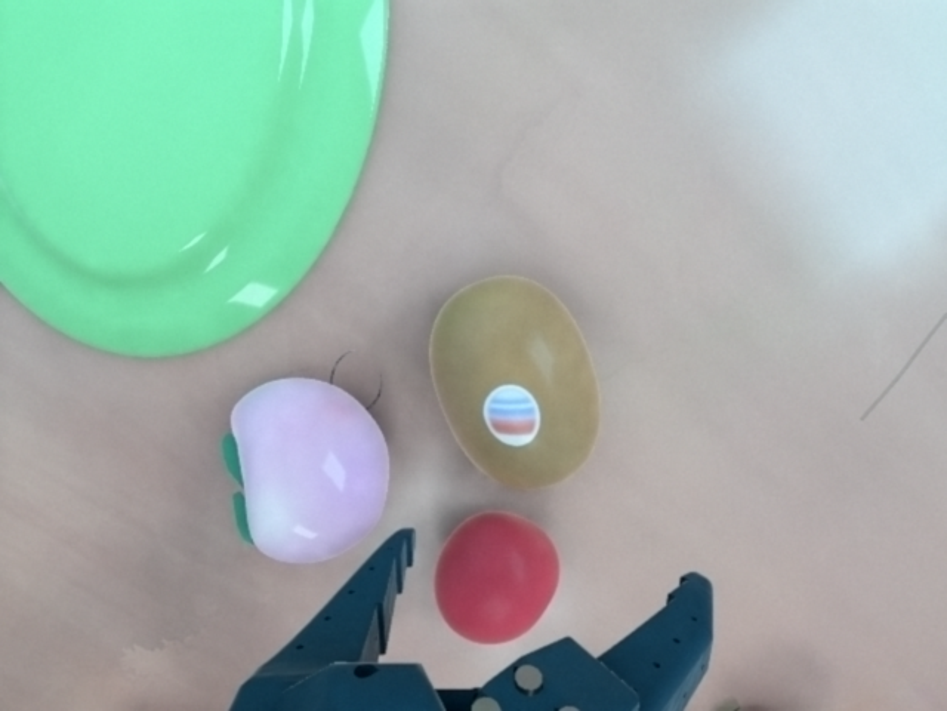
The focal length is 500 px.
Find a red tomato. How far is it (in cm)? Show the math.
Pixel: (491, 587)
Edge pixels: (441, 551), (548, 605)
Apparent size = √((548 − 441)² + (605 − 551)²) = 120 px
Real size ≈ 4.5 cm
Distance = focal length × real size ÷ apparent size = 500 × 4.5 ÷ 120 = 18.8 cm
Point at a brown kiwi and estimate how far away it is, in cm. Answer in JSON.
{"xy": [514, 344], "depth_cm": 15.1}
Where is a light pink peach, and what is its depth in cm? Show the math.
Pixel: (320, 464)
Edge pixels: (294, 377), (329, 558)
Apparent size = √((329 − 294)² + (558 − 377)²) = 184 px
Real size ≈ 6.2 cm
Distance = focal length × real size ÷ apparent size = 500 × 6.2 ÷ 184 = 16.8 cm
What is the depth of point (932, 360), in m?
0.22
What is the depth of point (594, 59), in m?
0.18
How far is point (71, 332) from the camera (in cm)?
19.3
